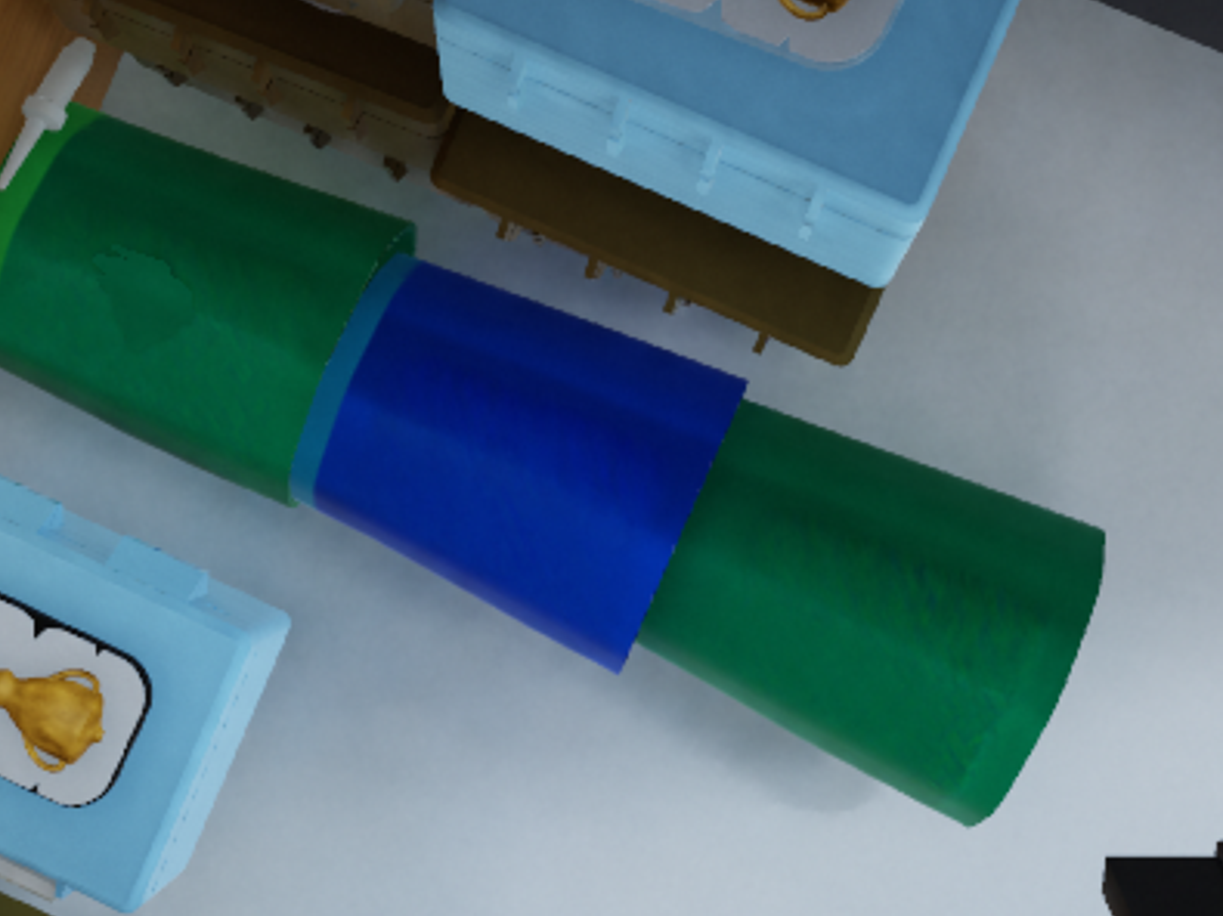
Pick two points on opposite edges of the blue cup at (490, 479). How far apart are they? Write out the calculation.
Physical size ~ 8.5 cm
Edges: (446, 581), (564, 312)
Size in pixels = sqrt((564 - 446)**2 + (581 - 312)**2) = 294 px
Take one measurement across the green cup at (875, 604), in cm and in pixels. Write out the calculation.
Physical size ~ 8.7 cm
Edges: (813, 745), (936, 467)
Size in pixels = sqrt((936 - 813)**2 + (745 - 467)**2) = 304 px
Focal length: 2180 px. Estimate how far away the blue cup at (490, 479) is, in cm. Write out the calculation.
Distance from the camera = focal length * physical size / size in pixels = 2180 * 8.5 / 294 = 63.0 cm
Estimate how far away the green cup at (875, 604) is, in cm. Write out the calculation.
Distance from the camera = focal length * physical size / size in pixels = 2180 * 8.7 / 304 = 62.4 cm
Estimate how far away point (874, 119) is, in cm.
47.9
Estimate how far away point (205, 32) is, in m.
0.561
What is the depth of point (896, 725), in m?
0.595
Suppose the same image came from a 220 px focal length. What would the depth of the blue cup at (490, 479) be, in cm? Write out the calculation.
Distance from the camera = focal length * physical size / size in pixels = 220 * 8.5 / 294 = 6.4 cm
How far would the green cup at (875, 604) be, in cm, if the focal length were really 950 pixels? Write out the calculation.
Distance from the camera = focal length * physical size / size in pixels = 950 * 8.7 / 304 = 27.2 cm
